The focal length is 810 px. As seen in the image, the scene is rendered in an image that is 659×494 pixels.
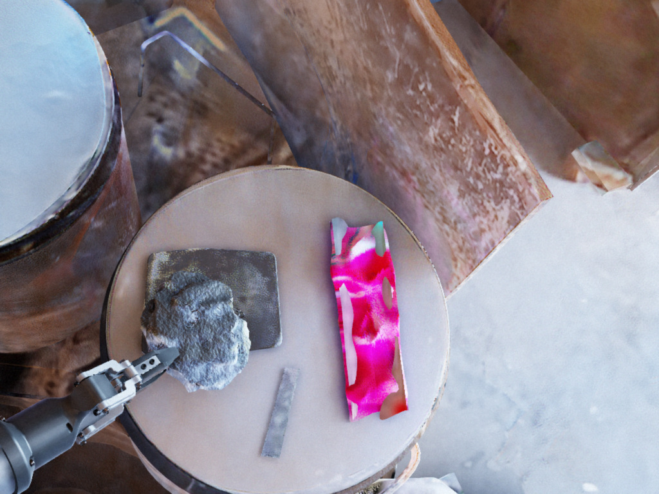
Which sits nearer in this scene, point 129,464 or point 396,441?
point 396,441

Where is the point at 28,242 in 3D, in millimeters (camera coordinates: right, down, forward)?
(-337, -5, 905)

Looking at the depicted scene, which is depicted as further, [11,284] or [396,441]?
[11,284]

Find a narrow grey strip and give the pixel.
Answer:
(289, 385)

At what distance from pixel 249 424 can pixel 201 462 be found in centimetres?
6.2

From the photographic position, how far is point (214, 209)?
0.933m

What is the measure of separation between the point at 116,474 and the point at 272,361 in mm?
890

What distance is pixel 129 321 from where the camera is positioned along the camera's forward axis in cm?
87.3

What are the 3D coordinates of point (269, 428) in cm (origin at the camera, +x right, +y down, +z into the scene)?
(-6.4, 19.2, 85.6)

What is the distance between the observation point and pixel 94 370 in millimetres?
706

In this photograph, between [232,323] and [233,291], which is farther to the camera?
[233,291]

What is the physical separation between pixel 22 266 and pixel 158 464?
28.2 cm

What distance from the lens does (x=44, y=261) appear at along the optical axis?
953 mm

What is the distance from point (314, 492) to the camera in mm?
847

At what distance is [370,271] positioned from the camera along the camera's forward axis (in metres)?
0.918

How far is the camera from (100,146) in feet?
3.090

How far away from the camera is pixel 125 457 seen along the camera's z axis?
1626 millimetres

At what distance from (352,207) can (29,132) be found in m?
0.382
